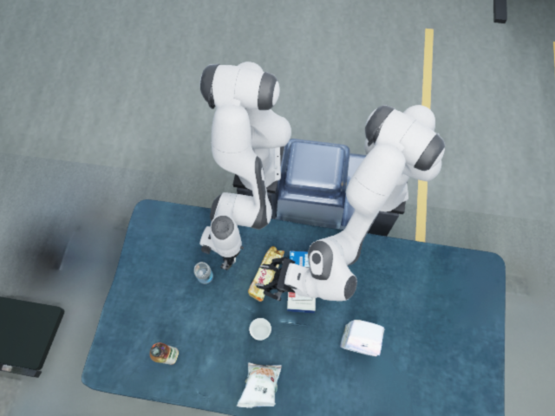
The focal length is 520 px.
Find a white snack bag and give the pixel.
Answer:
[262, 381]

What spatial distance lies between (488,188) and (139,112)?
203.2 centimetres

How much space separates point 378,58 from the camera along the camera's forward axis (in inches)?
125.00

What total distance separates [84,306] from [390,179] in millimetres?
1915

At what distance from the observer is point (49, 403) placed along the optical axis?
2.465m

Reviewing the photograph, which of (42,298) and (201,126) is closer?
(42,298)

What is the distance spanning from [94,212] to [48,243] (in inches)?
11.22

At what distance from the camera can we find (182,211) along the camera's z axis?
2.018 m

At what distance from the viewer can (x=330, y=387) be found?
1.778 meters

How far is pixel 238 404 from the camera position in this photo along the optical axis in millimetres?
1632

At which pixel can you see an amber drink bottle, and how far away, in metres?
(172, 354), 1.735 metres

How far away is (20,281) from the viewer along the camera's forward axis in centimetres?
268.4

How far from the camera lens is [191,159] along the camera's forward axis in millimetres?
2933

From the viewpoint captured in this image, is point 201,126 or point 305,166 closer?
point 305,166

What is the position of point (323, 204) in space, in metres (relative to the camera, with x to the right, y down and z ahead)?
(0.186, -0.012, 2.087)

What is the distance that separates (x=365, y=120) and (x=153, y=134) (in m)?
1.228

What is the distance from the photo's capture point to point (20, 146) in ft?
9.750

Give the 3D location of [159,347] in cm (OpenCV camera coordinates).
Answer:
(-37.8, 44.8, 166.9)

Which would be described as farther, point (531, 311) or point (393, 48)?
point (393, 48)
